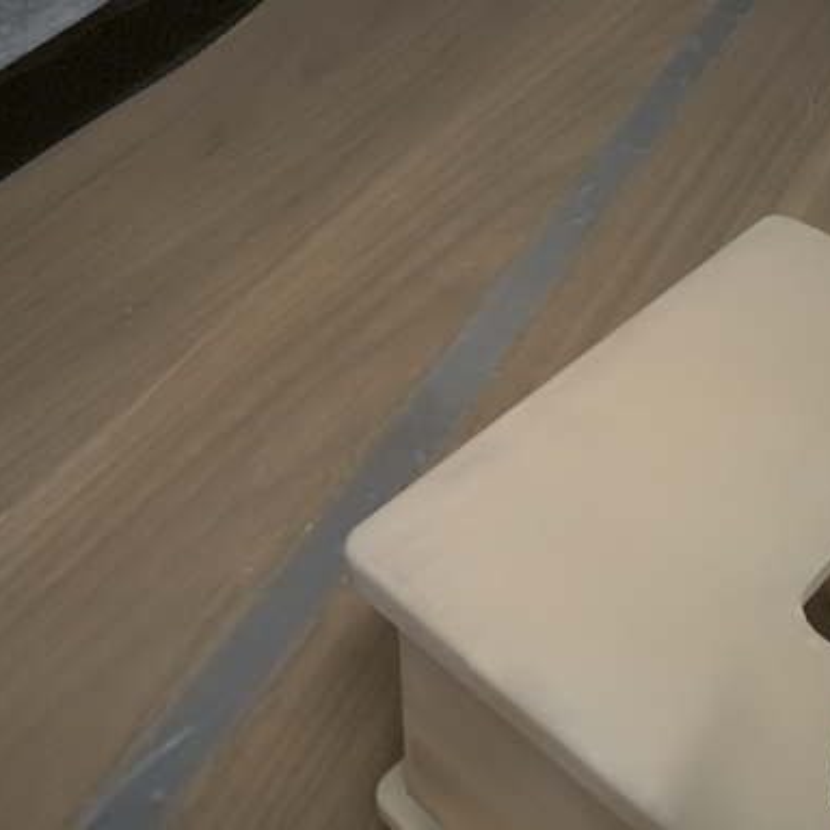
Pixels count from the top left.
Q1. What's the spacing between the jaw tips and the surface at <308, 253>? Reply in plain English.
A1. Distance from the fingertips to the surface at <308, 253>: 35 cm.

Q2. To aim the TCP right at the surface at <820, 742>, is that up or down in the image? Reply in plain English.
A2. To point right at the surface at <820, 742>, the image-frame shift for the gripper is down.

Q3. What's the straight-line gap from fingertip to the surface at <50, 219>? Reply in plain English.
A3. Distance from the claw tips to the surface at <50, 219> is estimated at 40 cm.

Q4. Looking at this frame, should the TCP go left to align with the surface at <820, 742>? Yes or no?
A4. no

